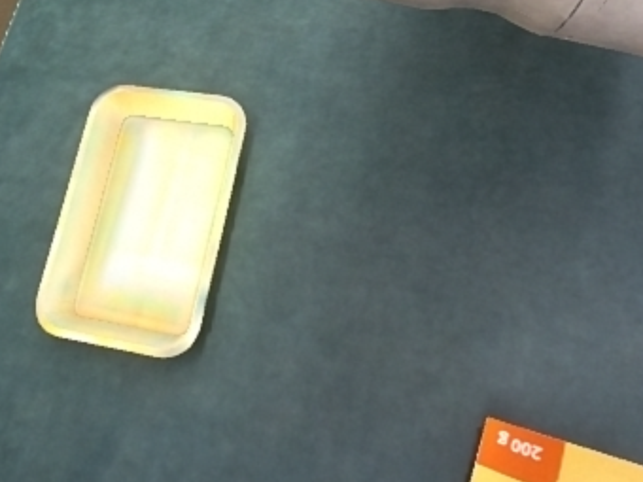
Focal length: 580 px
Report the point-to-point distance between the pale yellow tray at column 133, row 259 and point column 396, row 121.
~22.2cm
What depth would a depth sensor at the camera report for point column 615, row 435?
~36.7cm
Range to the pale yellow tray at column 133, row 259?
~42.9cm
